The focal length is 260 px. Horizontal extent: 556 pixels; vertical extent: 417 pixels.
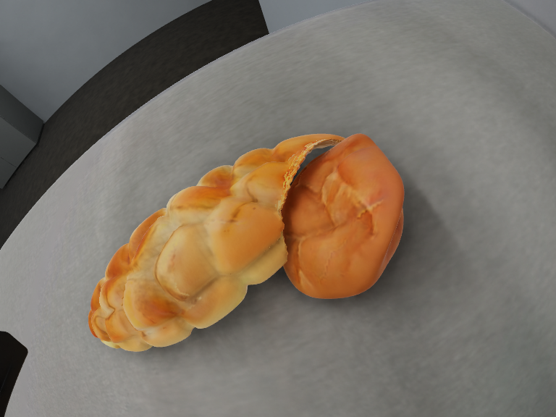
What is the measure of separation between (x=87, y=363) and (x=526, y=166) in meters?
0.36

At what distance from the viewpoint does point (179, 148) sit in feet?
0.62

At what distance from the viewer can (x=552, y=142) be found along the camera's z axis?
4.61 inches

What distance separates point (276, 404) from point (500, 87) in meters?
0.29

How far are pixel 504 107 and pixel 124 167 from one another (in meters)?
0.33

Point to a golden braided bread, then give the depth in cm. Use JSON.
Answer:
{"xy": [158, 304], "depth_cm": 10.5}

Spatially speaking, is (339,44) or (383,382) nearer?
(383,382)

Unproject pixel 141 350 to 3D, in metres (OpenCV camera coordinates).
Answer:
(-0.077, 0.079, 0.114)

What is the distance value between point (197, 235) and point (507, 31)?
1.323ft

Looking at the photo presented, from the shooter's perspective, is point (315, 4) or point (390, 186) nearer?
point (390, 186)

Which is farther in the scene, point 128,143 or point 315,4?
point 315,4

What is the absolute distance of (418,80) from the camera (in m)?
0.16

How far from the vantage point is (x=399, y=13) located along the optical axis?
205mm

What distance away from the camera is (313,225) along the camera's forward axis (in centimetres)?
10.9

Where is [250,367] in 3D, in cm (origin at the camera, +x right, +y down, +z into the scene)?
(-1.5, 8.6, 12.0)

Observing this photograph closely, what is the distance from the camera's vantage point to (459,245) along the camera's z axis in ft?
0.39

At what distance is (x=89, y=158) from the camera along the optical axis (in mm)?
222

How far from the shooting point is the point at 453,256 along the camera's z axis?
0.382 feet

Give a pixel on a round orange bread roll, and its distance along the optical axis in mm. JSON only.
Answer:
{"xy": [361, 182], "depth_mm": 95}
